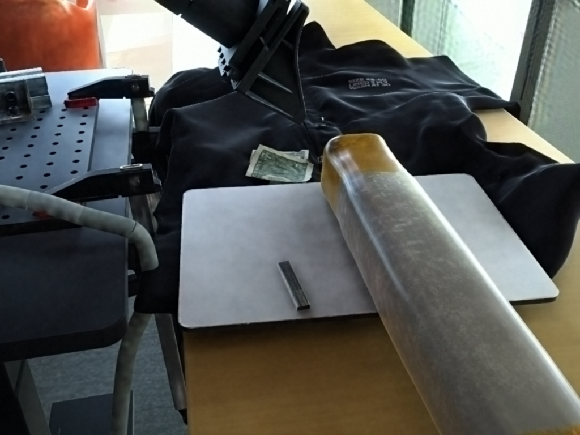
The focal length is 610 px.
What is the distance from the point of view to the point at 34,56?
1687mm

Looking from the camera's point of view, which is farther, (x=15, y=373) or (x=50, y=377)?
(x=50, y=377)

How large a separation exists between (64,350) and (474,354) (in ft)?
0.892

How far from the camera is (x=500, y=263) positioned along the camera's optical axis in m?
0.512

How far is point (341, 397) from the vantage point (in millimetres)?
415

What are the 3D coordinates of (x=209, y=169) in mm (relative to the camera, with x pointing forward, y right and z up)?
(648, -85, 51)

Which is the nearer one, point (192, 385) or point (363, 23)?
point (192, 385)

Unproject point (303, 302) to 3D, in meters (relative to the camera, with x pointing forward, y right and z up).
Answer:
(0.464, 0.010, -0.064)

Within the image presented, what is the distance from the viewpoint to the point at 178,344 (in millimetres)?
905

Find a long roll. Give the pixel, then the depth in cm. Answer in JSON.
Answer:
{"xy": [371, 200], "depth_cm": 48.2}

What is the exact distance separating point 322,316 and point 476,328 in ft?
0.427

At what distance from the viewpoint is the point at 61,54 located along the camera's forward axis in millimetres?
1709

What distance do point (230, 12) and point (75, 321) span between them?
0.305 meters

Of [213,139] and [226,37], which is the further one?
[213,139]

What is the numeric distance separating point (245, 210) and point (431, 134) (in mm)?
250

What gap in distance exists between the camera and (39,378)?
1.372 m

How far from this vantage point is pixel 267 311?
0.461m

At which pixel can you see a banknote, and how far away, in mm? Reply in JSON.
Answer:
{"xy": [265, 167], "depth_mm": 662}

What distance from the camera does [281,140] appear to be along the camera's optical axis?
73.9cm

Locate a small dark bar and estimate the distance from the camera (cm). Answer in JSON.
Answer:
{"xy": [286, 271], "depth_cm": 49.6}
